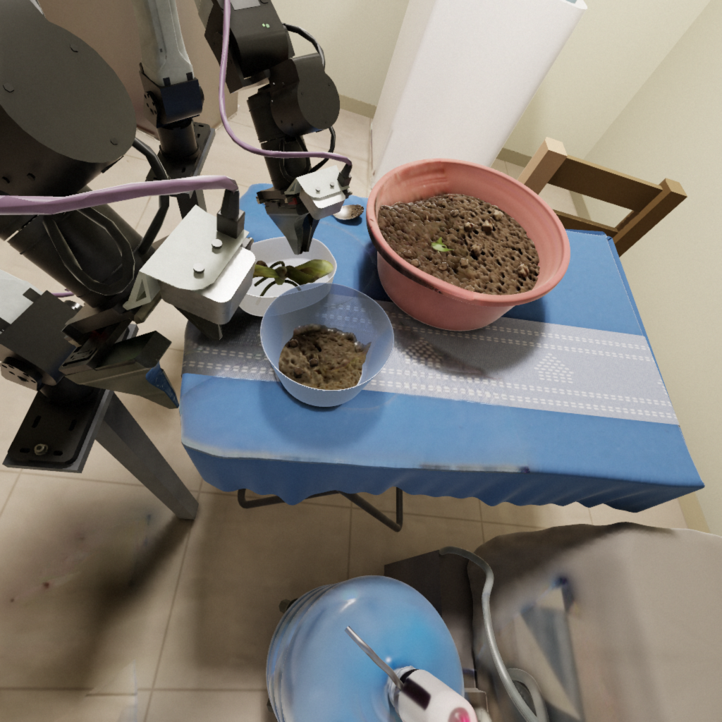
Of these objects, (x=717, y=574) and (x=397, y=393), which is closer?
(x=397, y=393)

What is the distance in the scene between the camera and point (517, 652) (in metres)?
0.725

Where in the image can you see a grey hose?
(508, 684)

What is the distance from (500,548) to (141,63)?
1066 mm

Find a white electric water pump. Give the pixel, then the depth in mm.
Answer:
(431,702), 501 mm

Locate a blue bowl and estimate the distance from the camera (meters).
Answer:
(320, 333), 0.627 meters

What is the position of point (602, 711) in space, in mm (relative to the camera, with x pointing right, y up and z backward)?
(346, -503, -595)

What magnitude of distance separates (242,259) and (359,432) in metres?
0.367

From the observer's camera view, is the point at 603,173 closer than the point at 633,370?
No

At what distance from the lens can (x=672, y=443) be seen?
63.5 cm

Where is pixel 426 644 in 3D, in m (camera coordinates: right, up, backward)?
(0.105, -0.449, -0.658)

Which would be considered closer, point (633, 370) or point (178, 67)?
point (178, 67)

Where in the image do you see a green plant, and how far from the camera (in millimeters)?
(316, 270), 616 millimeters

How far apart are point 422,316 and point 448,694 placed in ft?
1.644

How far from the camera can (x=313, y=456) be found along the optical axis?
0.538 metres

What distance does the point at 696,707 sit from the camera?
0.556 metres

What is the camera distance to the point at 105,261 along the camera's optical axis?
25.1 centimetres

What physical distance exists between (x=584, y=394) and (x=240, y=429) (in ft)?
1.719

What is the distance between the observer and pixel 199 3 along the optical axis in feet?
1.518

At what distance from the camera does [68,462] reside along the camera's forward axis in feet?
1.558

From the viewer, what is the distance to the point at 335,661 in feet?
2.062
